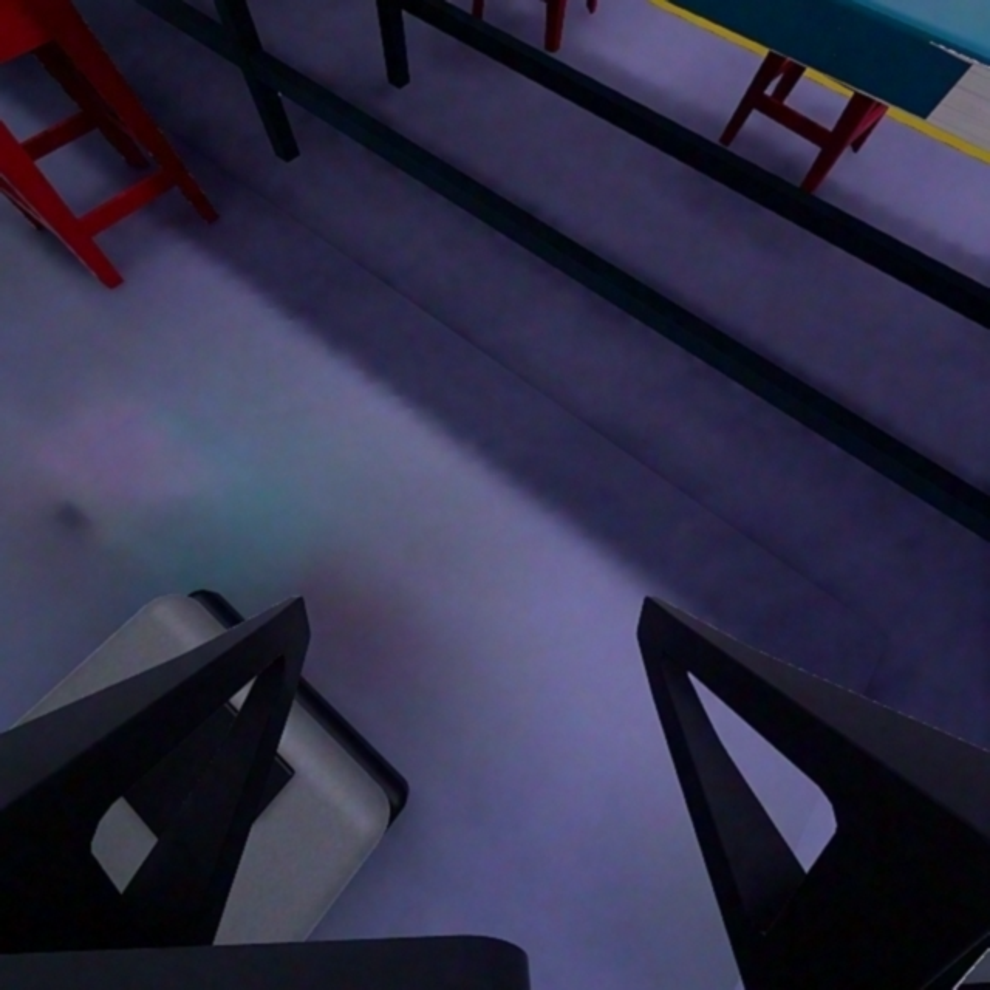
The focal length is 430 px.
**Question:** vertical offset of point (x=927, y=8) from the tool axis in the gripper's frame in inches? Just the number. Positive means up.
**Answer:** 7.6

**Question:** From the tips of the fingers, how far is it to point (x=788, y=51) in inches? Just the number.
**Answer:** 12.5

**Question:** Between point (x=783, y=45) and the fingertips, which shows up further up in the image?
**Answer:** point (x=783, y=45)

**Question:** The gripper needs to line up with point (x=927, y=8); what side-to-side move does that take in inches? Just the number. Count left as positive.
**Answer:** -8.2

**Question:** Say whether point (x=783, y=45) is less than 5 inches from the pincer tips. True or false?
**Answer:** false

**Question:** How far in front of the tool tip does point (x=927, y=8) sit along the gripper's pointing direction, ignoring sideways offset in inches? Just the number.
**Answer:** 6.8

